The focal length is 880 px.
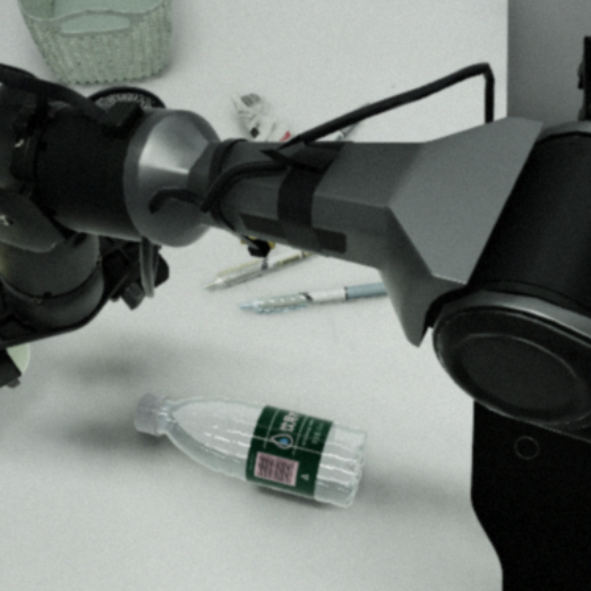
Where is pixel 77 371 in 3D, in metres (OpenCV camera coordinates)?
(-0.183, 0.064, 0.748)

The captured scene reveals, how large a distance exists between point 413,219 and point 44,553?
1.567ft

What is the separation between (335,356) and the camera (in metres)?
0.751

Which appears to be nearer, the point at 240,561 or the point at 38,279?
the point at 38,279

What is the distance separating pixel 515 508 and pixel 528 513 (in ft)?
0.036

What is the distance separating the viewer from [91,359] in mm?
755

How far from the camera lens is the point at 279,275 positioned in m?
0.804

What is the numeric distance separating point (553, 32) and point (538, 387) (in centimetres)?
104.8

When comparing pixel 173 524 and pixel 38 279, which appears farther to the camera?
pixel 173 524

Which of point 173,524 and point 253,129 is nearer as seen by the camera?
point 173,524

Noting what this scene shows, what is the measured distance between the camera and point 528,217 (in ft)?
0.955

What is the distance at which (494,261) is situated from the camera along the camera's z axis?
28.5cm

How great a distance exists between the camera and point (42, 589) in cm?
63.9

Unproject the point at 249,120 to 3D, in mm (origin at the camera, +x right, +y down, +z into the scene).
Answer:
(-44, -171, 883)

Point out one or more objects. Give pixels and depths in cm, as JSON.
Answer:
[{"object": "grey-green basket", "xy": [90, 25], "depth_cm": 101.0}, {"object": "beige grip pen", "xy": [292, 253], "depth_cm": 80.3}, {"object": "blue-grey grip pen", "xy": [300, 301], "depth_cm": 77.5}, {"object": "clear water bottle", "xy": [282, 439], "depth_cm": 63.9}]

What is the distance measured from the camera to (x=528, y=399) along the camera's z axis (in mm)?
293

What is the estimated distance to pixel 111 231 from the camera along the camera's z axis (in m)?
0.379

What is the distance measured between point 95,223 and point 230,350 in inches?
15.26
